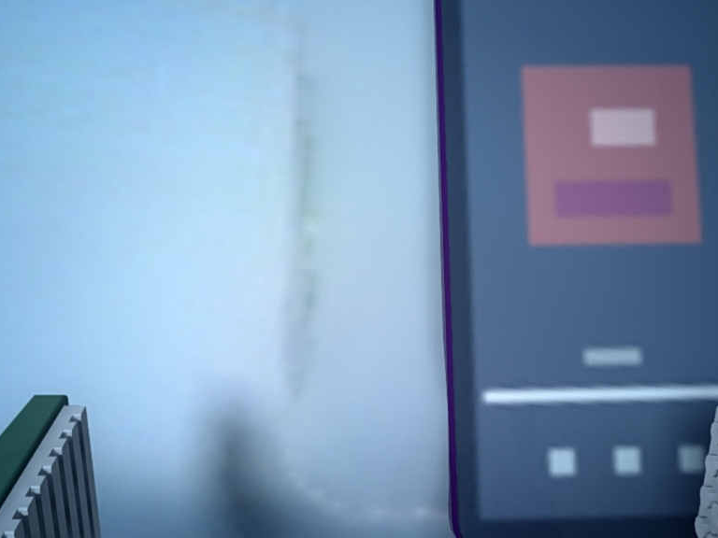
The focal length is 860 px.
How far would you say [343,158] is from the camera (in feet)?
0.633

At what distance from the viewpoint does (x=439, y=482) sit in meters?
0.184

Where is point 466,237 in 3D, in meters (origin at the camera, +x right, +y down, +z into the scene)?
(0.023, -0.007, 0.186)

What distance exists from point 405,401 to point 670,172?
7.7cm

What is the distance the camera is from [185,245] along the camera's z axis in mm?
189

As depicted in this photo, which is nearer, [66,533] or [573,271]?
[66,533]

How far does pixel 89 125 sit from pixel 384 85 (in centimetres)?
6.7

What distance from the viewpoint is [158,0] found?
7.63 inches

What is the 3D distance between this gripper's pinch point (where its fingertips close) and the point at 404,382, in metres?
0.050

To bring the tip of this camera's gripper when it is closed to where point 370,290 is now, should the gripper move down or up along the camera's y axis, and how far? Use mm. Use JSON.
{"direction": "up", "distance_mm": 19}

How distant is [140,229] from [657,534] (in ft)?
0.423

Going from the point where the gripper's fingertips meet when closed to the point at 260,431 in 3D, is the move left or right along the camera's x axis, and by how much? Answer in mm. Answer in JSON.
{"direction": "left", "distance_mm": 27}

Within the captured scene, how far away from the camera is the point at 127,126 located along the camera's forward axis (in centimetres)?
19.0

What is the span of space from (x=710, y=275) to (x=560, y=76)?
55 mm

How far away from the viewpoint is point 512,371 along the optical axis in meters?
0.183

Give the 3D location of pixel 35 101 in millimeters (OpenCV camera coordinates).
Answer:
(-72, -37, 188)

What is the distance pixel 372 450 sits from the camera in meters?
0.184

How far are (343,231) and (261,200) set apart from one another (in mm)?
20

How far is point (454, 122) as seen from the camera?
0.188 m

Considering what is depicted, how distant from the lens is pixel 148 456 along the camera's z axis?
0.603ft

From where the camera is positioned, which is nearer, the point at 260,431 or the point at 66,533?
the point at 66,533

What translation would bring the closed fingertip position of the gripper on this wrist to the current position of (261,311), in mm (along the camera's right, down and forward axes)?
(-27, -14, 53)

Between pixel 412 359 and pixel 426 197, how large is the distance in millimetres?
36

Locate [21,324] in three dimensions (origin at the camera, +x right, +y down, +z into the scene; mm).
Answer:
(-73, 12, 184)
